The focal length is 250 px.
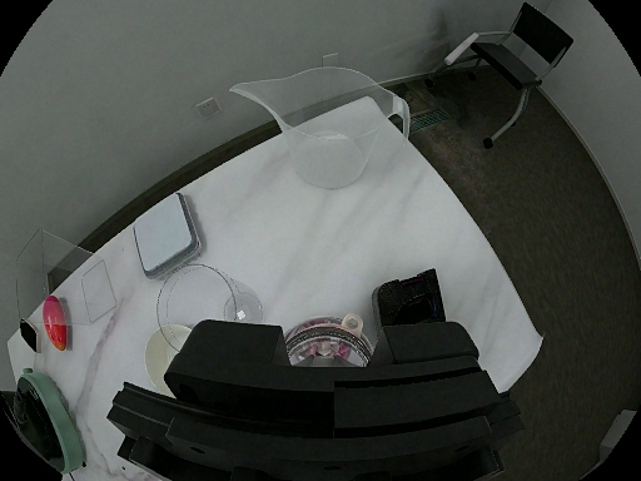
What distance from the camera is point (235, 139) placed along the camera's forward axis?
1.250 m

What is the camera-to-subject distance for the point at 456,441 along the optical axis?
2.3cm

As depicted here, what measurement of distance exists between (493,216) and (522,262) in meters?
0.326

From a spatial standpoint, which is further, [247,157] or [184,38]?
[184,38]

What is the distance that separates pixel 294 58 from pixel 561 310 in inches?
82.81

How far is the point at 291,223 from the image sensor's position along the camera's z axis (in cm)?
37.9

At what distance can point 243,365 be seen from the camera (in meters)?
0.037

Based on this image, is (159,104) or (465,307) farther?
(159,104)

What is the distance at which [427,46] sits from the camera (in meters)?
1.188

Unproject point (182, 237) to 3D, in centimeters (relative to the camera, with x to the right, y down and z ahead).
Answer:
(-21.4, -0.5, 34.4)

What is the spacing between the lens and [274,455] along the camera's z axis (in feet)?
0.076

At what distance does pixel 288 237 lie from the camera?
0.372 meters

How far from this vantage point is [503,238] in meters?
1.127

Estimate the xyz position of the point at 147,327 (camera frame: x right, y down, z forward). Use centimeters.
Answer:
(-29.0, 14.6, 32.7)

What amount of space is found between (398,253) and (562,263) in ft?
5.437

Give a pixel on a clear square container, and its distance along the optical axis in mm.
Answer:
[75,294], 232 mm

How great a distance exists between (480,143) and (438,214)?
54.98 inches

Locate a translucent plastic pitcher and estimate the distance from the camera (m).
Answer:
[358,133], 0.401 m

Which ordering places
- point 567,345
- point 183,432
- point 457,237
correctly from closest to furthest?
point 183,432
point 457,237
point 567,345
